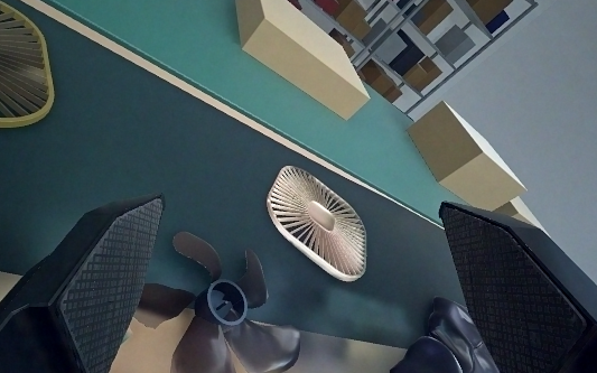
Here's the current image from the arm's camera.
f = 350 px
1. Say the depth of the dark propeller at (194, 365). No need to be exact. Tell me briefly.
Estimated at 23 cm.
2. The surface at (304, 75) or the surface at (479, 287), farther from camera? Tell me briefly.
The surface at (304, 75) is further away.
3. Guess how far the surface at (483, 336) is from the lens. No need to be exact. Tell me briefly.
I'd say 9 cm.
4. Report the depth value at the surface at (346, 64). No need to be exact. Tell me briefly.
85 cm from the camera.
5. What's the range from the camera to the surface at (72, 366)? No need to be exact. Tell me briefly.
Close to 6 cm.
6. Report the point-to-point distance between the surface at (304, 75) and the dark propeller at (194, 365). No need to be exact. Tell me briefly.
~61 cm
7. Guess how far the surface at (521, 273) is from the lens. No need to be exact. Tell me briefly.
Close to 8 cm.
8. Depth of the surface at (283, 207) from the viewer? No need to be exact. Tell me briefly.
It's about 42 cm away.
